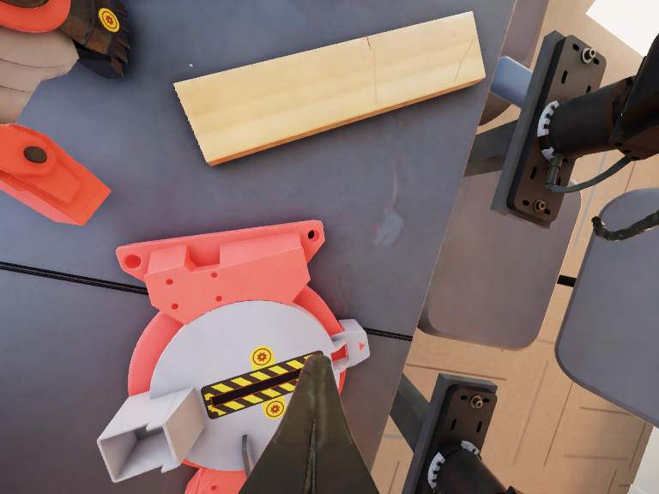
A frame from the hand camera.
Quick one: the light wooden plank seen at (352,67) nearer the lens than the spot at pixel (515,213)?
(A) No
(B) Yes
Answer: B
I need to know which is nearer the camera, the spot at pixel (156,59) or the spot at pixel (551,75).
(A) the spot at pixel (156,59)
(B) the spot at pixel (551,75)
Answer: A
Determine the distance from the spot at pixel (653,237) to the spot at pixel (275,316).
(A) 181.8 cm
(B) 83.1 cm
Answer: B
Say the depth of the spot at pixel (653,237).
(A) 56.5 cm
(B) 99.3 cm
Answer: A
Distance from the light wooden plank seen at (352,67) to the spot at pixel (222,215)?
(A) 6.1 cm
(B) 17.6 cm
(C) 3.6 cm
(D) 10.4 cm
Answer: B
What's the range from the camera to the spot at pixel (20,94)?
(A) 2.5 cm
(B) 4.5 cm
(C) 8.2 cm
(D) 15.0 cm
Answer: D
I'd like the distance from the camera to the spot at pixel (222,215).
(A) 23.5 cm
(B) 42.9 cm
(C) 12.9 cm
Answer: A
